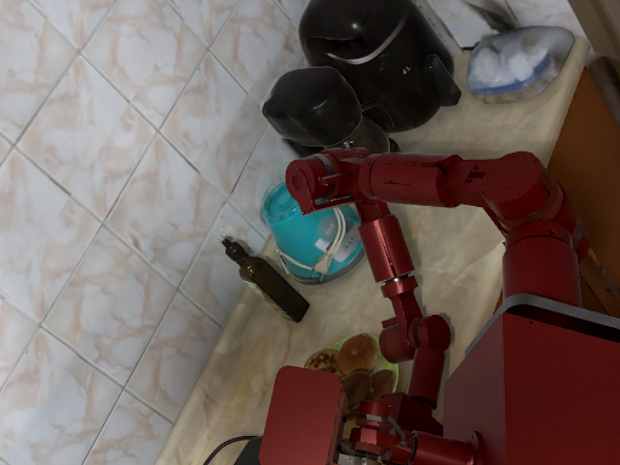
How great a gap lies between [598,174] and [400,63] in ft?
1.554

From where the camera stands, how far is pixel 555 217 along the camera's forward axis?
3.961 ft

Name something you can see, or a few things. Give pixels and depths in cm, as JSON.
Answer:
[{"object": "dark oil bottle", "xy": [292, 306], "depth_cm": 175.8}, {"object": "brown cake", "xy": [350, 360], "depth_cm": 161.5}, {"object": "black kitchen appliance", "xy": [299, 99], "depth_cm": 176.8}]

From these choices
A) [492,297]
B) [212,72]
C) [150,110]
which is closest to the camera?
[492,297]

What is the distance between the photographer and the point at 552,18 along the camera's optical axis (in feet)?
5.962

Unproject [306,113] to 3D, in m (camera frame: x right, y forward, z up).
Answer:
(-0.006, 1.743, 0.219)

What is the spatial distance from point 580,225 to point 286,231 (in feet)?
2.083

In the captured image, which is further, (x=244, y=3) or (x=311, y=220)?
(x=244, y=3)

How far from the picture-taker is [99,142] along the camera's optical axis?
5.261 feet

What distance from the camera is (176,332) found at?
5.657 feet

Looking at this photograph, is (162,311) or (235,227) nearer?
(162,311)

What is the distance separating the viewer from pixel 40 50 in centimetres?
152.0

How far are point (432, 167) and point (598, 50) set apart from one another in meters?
0.737

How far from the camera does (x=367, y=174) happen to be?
4.472ft

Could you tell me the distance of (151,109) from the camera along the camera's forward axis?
168.5 centimetres

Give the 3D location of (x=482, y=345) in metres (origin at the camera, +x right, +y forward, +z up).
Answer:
(0.192, 1.053, -0.126)

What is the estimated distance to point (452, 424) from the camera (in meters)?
1.079

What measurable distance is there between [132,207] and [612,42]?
954 millimetres
